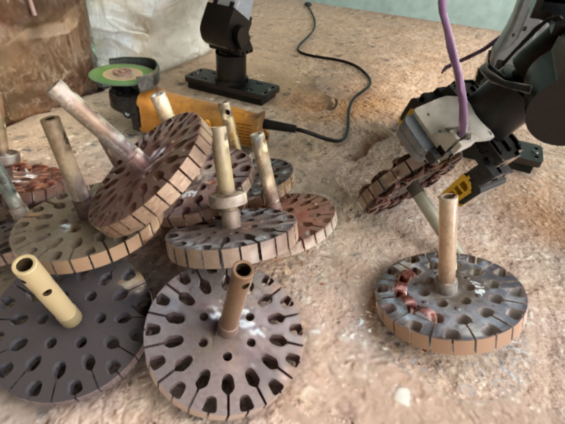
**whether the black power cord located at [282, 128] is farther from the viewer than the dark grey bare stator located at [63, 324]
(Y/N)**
Y

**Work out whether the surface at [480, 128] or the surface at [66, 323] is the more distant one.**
the surface at [480, 128]

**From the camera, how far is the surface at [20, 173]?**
roughly 54.0 cm

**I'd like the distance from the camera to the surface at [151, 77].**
roughly 65.9 cm

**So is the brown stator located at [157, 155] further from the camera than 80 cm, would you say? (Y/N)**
N

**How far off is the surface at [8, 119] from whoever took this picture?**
roughly 71.0 cm

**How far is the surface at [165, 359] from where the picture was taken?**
roughly 33.3 cm

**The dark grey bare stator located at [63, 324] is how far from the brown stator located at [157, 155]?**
roughly 16.4 cm

